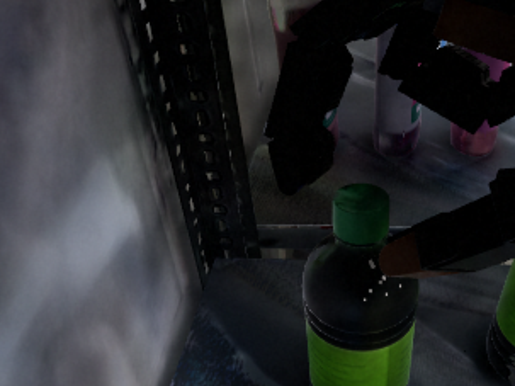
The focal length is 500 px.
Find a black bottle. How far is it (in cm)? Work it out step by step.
Pixel: (347, 335)
Endpoints: (306, 315), (415, 315)
Size in pixels = 415 − 306 = 109 px
Physical size ≈ 6.4 cm
Distance = focal length × physical size ÷ size in pixels = 500 × 6.4 ÷ 109 = 29.4 cm
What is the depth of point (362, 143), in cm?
68.8
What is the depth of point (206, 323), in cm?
44.5
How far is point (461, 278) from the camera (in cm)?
47.9
